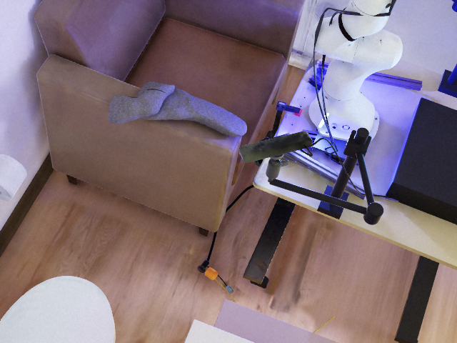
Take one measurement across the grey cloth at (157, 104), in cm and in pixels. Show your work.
Actual size ≈ 38.1 cm
Endpoints: (111, 100), (231, 112)
Size in pixels = √((231 - 111)² + (112 - 100)²) = 121 px
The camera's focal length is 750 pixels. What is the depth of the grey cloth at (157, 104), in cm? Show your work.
Distance = focal length × actual size / size in pixels = 750 × 38.1 / 121 = 236.2 cm
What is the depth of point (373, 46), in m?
2.04
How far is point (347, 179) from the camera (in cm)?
208.0
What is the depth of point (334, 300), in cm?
288.4
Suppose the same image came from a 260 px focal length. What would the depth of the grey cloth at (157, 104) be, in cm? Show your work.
Distance = focal length × actual size / size in pixels = 260 × 38.1 / 121 = 81.9 cm
